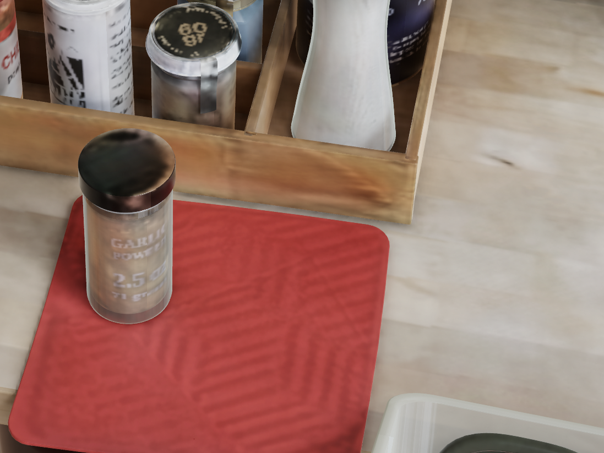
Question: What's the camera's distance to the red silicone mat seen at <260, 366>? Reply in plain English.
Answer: Roughly 1023 mm.

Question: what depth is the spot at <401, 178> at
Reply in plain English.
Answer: Somewhere near 1076 mm.

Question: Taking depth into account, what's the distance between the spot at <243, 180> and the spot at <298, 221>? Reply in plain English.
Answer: My estimate is 40 mm.

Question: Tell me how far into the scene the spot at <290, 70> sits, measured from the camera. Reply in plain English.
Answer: Around 1177 mm.

